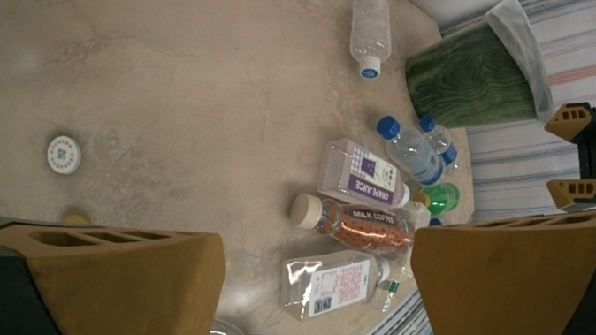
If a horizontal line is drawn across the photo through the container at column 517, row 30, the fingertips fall below it.
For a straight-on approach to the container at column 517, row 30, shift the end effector 326 millimetres right and 191 millimetres up.
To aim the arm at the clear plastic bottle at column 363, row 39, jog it 86 millimetres right and 161 millimetres up.
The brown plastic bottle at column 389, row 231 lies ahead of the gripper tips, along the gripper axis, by 193 millimetres.
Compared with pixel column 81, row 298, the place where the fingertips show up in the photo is higher.
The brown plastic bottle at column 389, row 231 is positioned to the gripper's right.
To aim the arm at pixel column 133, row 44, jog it 164 millimetres left and 119 millimetres up.
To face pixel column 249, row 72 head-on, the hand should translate 60 millimetres left and 96 millimetres up.
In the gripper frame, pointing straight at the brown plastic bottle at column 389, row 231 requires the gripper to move down.
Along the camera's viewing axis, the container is 242 millimetres out.
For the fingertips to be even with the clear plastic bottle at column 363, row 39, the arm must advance 266 millimetres.
